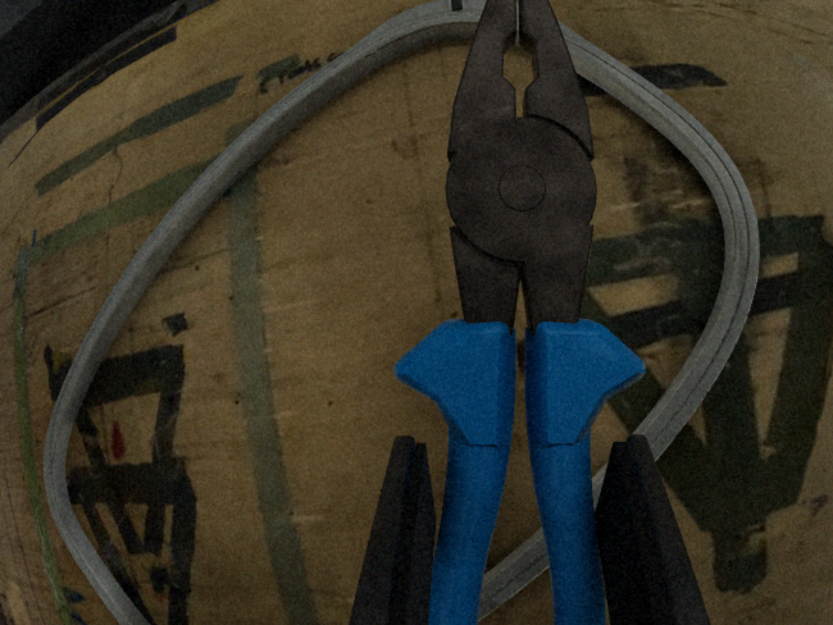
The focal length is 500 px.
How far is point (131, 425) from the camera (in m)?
0.20
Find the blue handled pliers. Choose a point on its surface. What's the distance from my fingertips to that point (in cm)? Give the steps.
Where the fingertips would meet: at (519, 483), depth: about 10.8 cm
Blue handled pliers: at (526, 215), depth: about 9.5 cm
Ahead = object depth - fingertip depth = 9.5 - 10.8 = -1.3 cm
Right of the fingertips: about 0.1 cm
Down from the fingertips: about -5.7 cm
Straight-line distance = sqrt(ahead^2 + right^2 + down^2) = sqrt((-1.3)^2 + 0.1^2 + (-5.7)^2) = 5.8 cm
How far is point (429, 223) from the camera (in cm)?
18.8
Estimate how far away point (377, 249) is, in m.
0.19
